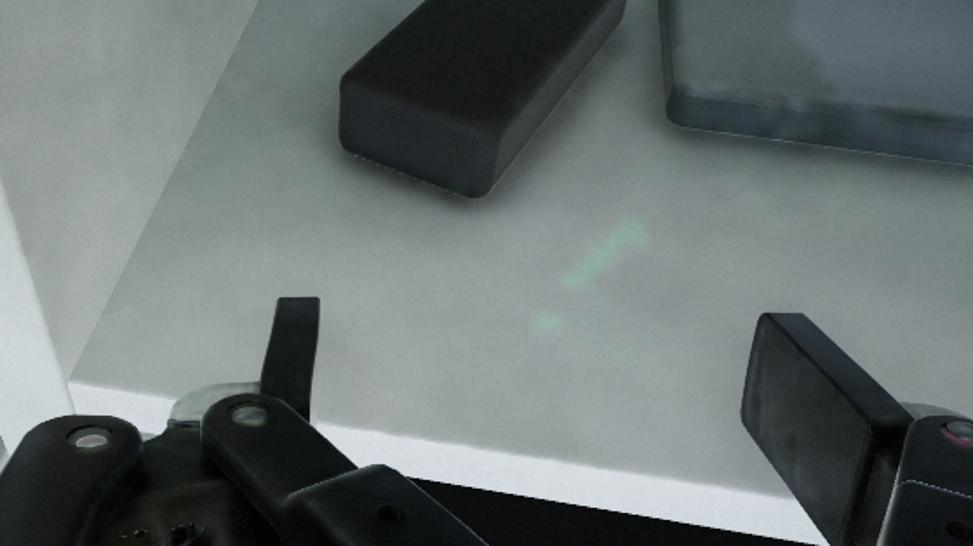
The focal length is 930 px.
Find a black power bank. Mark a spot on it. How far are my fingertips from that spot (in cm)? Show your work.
Where the fingertips would meet: pixel (525, 332), depth ≈ 17.0 cm
Black power bank: pixel (456, 44), depth ≈ 24.8 cm
Ahead = object depth − fingertip depth = 24.8 − 17.0 = 7.8 cm
Right of the fingertips ≈ -0.3 cm
Down from the fingertips ≈ -7.1 cm
Total distance = √(ahead² + right² + down²) = √(7.8² + (-0.3)² + (-7.1)²) = 10.6 cm
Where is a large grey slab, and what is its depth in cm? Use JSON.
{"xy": [775, 25], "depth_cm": 27.8}
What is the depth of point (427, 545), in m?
0.09
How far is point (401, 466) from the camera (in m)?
0.20
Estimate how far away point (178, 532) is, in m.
0.12
